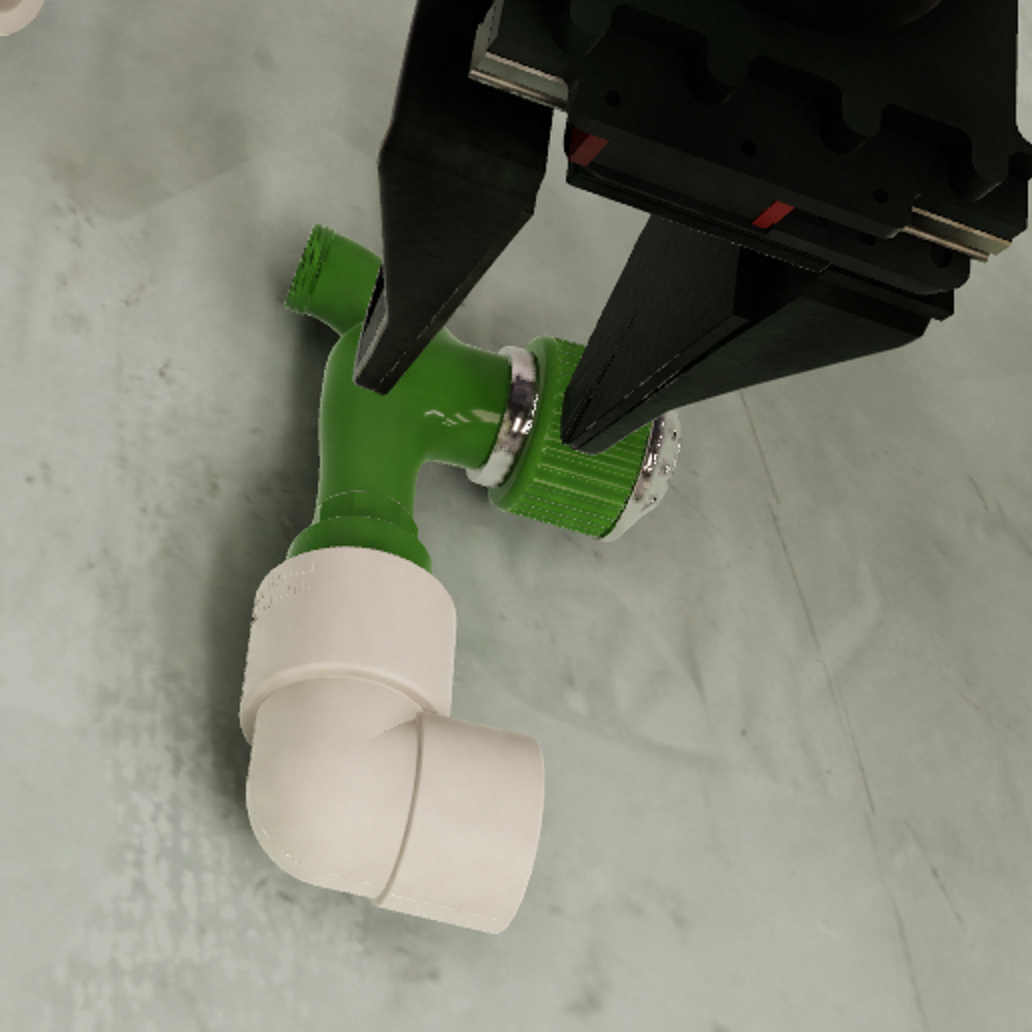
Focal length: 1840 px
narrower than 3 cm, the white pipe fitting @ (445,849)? No.
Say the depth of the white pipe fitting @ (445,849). 28.9 cm.
